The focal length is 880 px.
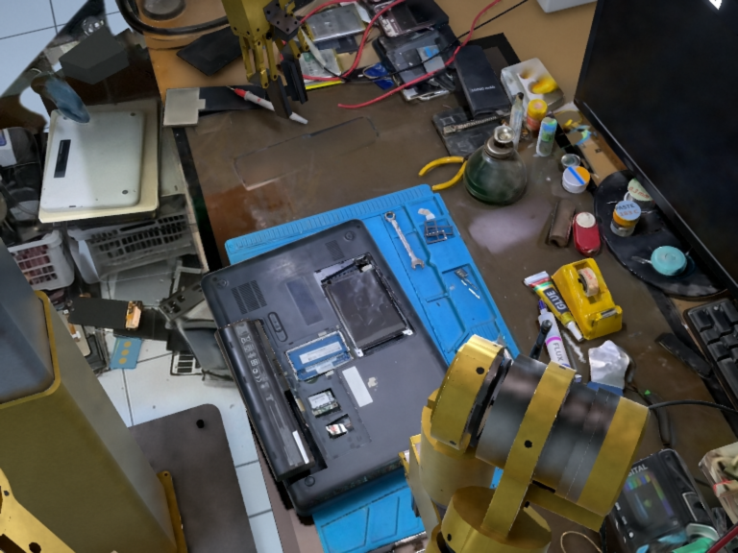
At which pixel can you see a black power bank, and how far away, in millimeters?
(480,83), 1300 millimeters

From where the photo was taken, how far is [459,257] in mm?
1160

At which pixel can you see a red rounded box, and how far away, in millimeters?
(582, 220), 1181 millimeters

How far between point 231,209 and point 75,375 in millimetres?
306

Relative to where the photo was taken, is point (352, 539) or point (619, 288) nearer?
point (352, 539)

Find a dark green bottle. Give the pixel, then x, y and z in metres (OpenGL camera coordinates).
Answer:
(494, 177), at (0.167, 0.133, -1.181)

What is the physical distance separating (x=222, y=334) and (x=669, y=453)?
514mm

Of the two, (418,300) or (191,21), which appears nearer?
(418,300)

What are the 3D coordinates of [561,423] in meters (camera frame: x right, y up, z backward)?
(0.099, -0.076, -0.454)

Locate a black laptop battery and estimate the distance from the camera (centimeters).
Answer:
[263, 374], 101.8 centimeters

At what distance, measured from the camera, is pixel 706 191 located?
1.015 m

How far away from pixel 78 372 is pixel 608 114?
79.1 centimetres

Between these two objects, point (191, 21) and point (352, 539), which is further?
point (191, 21)

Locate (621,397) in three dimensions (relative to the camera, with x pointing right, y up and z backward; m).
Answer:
(0.133, -0.064, -0.468)

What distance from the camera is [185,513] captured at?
1730 millimetres

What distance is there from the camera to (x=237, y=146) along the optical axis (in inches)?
50.77

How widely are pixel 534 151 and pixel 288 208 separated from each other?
1.191ft

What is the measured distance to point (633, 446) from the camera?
443mm

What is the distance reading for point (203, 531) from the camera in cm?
170.9

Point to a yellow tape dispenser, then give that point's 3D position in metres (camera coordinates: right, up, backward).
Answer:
[594, 292], at (0.278, -0.020, -1.093)

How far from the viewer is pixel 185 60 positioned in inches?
54.66

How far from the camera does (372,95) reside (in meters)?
1.341
